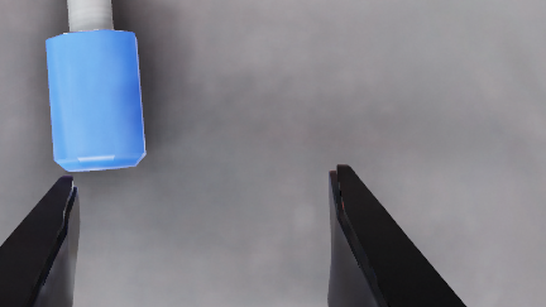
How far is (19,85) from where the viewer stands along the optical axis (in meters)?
0.17

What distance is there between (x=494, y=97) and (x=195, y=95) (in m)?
0.06

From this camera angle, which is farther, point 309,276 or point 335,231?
point 309,276

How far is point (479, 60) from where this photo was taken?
0.576 ft

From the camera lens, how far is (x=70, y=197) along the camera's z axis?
0.13 m

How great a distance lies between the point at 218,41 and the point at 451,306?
80 mm

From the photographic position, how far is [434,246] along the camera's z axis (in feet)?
0.59

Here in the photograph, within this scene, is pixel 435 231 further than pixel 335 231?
Yes

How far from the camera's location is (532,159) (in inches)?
7.06

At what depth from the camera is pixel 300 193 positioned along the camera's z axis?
17.6 centimetres

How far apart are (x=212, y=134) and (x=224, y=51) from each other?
0.02 m

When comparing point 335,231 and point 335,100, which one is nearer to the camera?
point 335,231

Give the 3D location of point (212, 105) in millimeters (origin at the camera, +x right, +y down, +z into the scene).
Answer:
(-12, -9, 172)

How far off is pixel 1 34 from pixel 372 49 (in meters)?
0.07

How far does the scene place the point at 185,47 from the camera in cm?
17.0

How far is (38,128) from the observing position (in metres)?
0.17

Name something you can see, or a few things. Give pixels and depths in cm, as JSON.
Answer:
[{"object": "peg", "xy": [96, 80], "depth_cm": 15.1}]

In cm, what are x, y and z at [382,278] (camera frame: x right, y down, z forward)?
(1.4, 1.6, 11.2)
